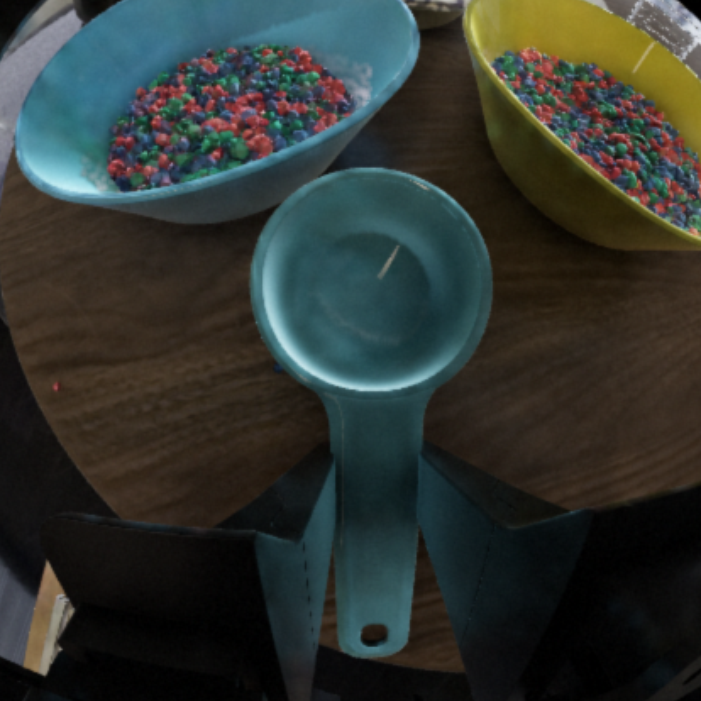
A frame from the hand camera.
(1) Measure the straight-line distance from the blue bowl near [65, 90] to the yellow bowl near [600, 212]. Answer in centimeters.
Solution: around 24.8 centimeters
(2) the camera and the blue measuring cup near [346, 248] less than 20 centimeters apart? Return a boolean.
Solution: true
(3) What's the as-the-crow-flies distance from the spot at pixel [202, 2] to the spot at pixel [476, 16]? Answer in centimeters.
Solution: around 14.8 centimeters
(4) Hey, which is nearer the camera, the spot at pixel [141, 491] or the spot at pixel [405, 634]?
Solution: the spot at pixel [405, 634]
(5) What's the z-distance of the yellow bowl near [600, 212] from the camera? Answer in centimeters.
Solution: around 12.8 centimeters
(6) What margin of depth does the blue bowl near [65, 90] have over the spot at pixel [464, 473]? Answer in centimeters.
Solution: around 5.3 centimeters
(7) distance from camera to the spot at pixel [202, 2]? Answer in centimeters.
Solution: around 15.5 centimeters
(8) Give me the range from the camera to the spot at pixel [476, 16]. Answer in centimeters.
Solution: around 13.5 centimeters
